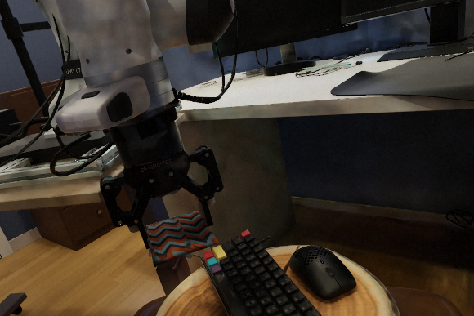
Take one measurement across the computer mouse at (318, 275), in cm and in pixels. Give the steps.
Actual span ~ 6.3 cm
Edge pixels: (308, 286), (337, 257)
Span in pixels = sqrt((337 - 308)**2 + (286 - 257)**2) = 41 px
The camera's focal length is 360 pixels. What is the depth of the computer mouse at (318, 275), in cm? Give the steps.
Distance from the camera = focal length * actual span / span in pixels = 360 * 6.3 / 41 = 55.3 cm
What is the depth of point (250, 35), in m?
1.36
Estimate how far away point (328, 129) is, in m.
1.68
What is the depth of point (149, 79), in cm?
36.6
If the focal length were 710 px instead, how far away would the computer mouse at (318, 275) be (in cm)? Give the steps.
Distance from the camera = focal length * actual span / span in pixels = 710 * 6.3 / 41 = 109.1 cm
